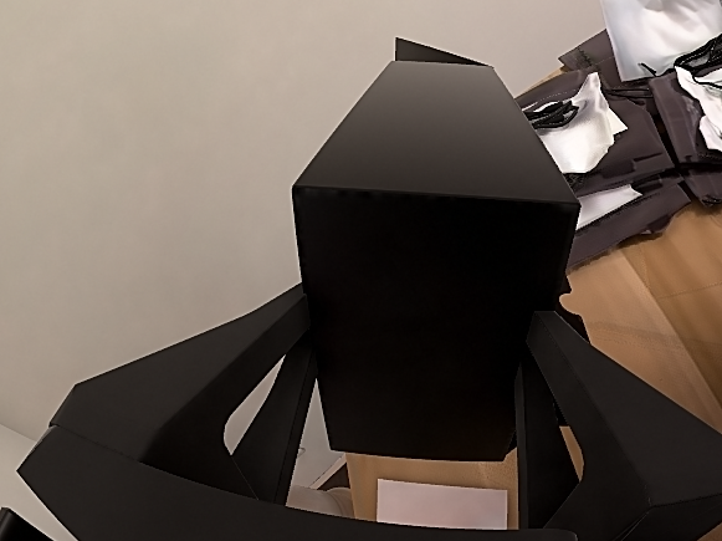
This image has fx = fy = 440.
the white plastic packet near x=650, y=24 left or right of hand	Right
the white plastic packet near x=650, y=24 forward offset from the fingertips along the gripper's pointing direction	359mm
